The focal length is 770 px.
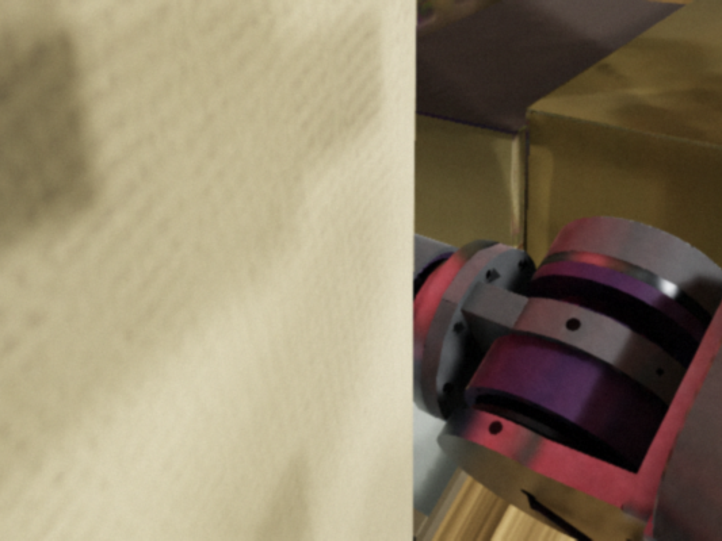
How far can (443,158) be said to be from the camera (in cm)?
80.2

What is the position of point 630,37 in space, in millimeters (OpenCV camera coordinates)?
(331, -287, 936)

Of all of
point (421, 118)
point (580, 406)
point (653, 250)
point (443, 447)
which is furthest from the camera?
point (421, 118)

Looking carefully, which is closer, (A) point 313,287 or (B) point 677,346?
(A) point 313,287

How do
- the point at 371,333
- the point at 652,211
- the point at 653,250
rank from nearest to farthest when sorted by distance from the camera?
the point at 371,333
the point at 653,250
the point at 652,211

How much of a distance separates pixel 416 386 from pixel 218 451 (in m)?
0.369

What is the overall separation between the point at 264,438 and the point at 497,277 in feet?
1.179

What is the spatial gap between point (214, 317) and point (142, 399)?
0.056 feet

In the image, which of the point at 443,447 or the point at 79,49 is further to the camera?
the point at 443,447

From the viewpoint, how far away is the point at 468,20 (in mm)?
1061

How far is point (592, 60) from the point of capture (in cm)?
87.7

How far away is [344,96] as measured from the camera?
13.7cm

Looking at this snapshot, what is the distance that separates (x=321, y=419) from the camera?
0.495 feet

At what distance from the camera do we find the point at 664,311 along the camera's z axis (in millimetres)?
416

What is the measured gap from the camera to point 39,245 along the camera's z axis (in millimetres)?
78

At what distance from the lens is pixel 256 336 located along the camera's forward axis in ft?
0.399

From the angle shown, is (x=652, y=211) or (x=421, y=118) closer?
(x=652, y=211)

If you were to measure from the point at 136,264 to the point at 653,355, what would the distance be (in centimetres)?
36.2

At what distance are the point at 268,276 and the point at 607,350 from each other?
318 mm

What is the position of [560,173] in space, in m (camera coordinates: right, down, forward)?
(0.190, -0.092, 0.729)

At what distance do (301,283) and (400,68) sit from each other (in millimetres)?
53

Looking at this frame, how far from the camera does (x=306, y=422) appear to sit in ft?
0.474

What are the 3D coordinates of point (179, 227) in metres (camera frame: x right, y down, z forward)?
(-0.023, -0.005, 0.099)
